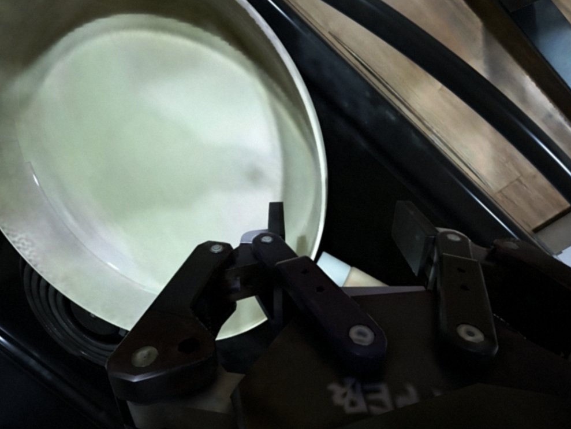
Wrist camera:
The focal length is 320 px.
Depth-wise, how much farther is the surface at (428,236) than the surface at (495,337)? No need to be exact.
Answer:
Estimated 2 inches.
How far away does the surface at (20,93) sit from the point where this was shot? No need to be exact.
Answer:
Its depth is about 10 inches.
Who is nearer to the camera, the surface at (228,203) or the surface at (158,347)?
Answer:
The surface at (158,347).
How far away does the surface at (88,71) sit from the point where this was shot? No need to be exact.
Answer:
10 inches.
